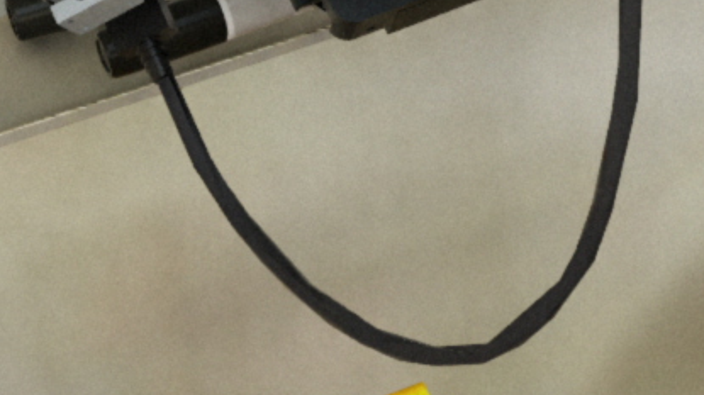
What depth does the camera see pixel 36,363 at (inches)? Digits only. 31.4
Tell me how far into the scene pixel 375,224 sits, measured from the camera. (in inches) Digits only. 32.6
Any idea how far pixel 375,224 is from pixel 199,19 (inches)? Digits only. 10.4
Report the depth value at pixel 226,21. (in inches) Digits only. 23.0
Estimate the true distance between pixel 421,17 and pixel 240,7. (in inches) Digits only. 3.6
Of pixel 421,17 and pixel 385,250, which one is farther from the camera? pixel 385,250
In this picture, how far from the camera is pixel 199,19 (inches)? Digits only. 22.9
